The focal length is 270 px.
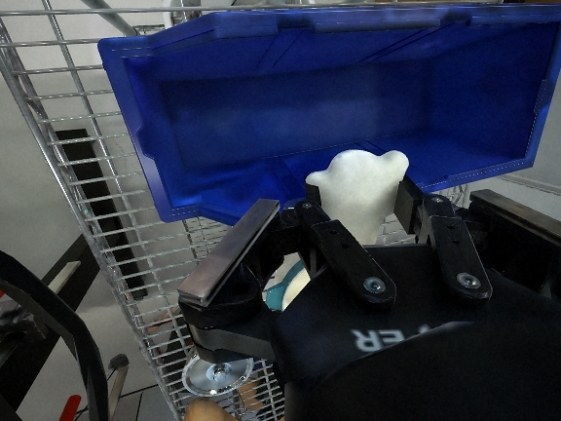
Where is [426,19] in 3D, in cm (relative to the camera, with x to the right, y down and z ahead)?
(9.9, -12.9, 17.4)

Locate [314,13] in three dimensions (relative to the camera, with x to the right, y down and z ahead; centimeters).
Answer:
(2.1, -11.7, 15.8)

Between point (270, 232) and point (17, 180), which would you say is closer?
point (270, 232)

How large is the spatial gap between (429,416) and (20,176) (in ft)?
3.88

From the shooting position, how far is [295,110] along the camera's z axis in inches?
12.00

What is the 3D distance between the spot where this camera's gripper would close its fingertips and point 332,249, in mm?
90

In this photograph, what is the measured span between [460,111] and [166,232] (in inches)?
40.21

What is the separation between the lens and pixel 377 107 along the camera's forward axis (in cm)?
32.7

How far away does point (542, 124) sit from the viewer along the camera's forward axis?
0.23m

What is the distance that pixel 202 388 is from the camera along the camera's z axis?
0.40 m

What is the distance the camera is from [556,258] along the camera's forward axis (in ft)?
0.26

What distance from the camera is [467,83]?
0.930ft

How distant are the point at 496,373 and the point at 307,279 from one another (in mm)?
381

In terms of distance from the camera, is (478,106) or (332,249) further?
(478,106)

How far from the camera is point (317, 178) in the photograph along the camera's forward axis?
0.15m

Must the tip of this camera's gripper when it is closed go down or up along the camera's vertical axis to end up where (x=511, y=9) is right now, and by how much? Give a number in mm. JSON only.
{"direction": "up", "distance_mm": 134}

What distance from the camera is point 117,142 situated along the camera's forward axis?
35.92 inches

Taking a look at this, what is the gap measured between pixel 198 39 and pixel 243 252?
0.455ft

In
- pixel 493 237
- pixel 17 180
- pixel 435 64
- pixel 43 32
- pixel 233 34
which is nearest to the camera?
pixel 493 237

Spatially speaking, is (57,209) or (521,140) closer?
(521,140)

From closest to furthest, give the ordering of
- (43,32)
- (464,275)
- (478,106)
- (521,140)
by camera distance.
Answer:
1. (464,275)
2. (521,140)
3. (478,106)
4. (43,32)

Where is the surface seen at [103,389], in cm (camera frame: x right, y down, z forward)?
(-5.5, 5.7, 8.9)

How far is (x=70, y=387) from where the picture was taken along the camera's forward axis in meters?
1.22

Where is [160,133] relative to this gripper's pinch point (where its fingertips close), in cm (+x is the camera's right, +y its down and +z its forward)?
(-15.2, -5.3, 8.1)

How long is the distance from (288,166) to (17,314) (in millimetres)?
377

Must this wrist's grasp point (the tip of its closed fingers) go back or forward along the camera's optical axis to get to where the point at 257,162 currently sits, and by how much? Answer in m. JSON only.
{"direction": "forward", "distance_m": 0.142}

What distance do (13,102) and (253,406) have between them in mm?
1314
